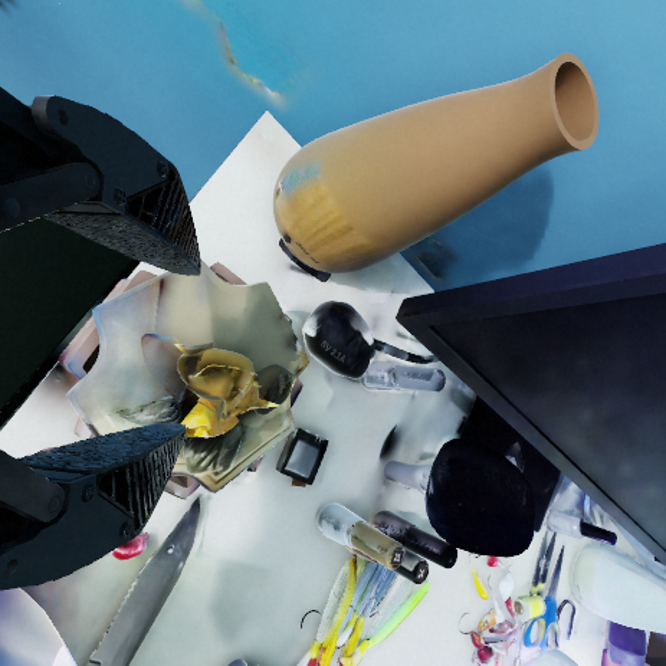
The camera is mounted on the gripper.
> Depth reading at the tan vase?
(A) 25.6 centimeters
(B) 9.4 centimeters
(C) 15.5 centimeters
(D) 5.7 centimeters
A
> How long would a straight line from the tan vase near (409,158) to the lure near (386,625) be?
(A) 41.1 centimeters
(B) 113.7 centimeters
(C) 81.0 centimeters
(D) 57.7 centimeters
A
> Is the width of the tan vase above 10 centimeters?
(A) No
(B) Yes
A
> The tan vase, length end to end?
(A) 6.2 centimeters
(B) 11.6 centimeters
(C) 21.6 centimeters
C
